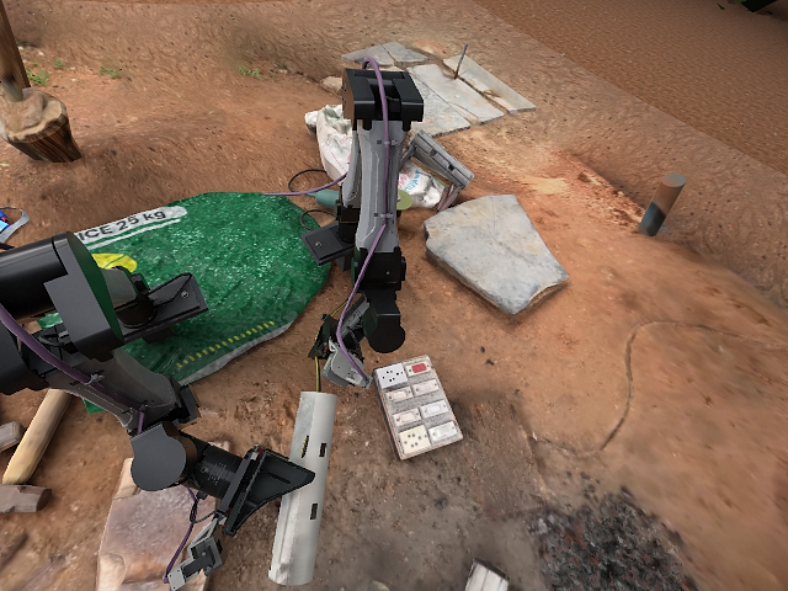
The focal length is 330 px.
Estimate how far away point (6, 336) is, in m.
0.27
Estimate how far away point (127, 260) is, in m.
0.80
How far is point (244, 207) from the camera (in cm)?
97.2
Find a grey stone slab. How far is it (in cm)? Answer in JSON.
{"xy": [473, 233], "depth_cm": 101.1}
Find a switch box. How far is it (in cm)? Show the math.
Location: (406, 414)
Endpoints: (400, 360), (430, 450)
Size in pixels = sqrt((430 - 400)**2 + (450 - 360)**2) = 95 px
Actual size ~ 19.0 cm
Depth = focal length * actual size / size in pixels = 330 * 19.0 / 95 = 66.0 cm
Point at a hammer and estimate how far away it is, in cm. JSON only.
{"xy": [31, 500], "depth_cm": 53.6}
